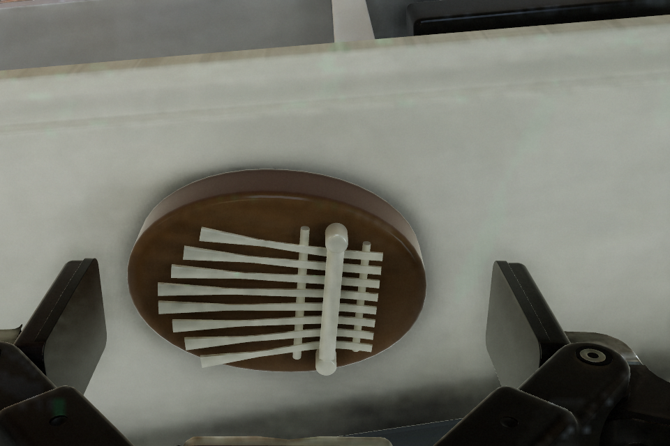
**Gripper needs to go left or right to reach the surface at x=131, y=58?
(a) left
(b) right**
a

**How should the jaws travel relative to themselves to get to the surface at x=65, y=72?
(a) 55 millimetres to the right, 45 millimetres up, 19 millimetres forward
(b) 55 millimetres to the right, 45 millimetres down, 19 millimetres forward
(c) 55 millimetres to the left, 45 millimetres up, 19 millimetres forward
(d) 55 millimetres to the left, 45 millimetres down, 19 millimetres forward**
c

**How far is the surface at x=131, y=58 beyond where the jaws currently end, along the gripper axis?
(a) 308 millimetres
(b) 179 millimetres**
a

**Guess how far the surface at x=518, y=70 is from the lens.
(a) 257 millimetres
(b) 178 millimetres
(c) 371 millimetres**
b

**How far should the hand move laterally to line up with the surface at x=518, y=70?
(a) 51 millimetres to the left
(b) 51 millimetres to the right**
b

